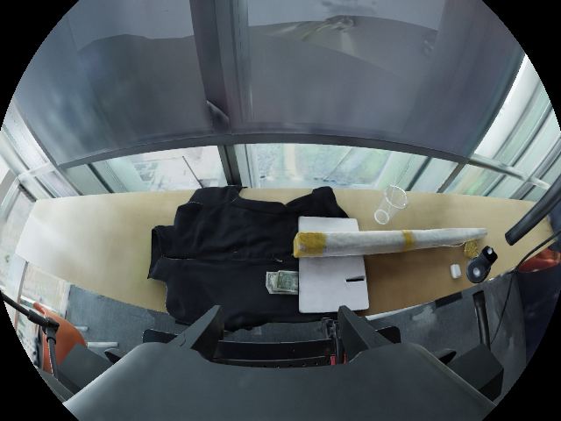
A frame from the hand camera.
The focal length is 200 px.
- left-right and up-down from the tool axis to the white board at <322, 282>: Right: 115 mm / down: 236 mm.
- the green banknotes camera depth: 509 mm.
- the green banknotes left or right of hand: Right.
